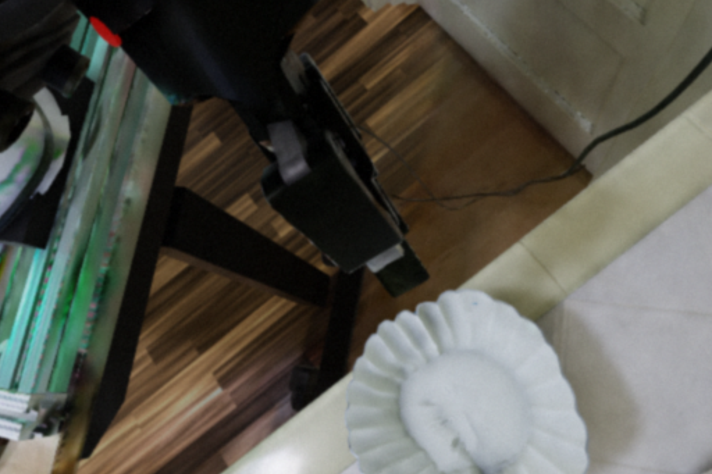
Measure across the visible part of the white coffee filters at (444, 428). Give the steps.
True size ≈ 13.4 cm
Endpoints: (358, 469), (562, 373)
Apparent size = √((562 - 358)² + (469 - 373)²) = 225 px
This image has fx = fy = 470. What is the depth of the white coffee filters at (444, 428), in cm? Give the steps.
Distance = focal length × true size / apparent size = 470 × 13.4 / 225 = 28.0 cm
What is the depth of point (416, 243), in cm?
132.0
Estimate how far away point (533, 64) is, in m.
1.158
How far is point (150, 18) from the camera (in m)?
0.145
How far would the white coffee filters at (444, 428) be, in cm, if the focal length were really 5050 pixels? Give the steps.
Distance = focal length × true size / apparent size = 5050 × 13.4 / 225 = 300.8 cm
